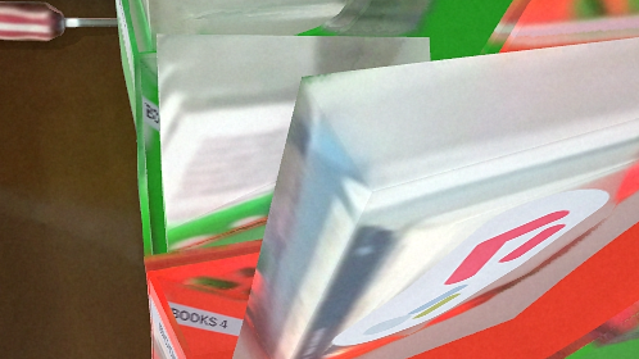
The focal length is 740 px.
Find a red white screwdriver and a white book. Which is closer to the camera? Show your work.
Red white screwdriver: pixel (32, 25), depth: about 44.1 cm
White book: pixel (409, 233), depth: about 19.0 cm
Comparison: 19.0 < 44.1
Closer: white book
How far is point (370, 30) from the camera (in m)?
0.329
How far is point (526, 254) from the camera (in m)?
0.290
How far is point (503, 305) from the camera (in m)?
0.390
